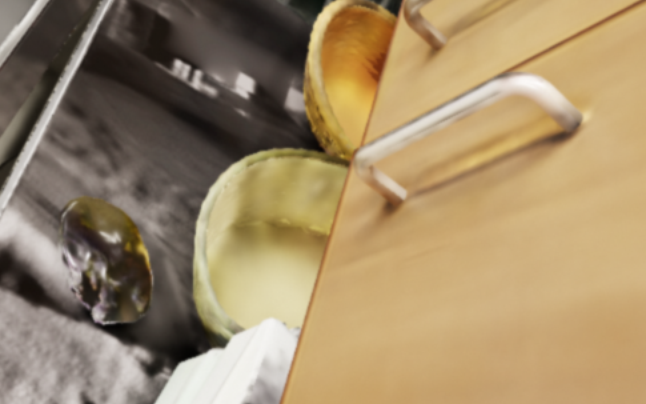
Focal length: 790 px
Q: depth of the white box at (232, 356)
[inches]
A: 18.4 inches
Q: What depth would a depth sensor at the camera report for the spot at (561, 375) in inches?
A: 9.5 inches
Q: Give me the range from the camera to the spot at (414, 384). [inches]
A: 11.6 inches
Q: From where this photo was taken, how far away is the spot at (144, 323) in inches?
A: 21.2 inches
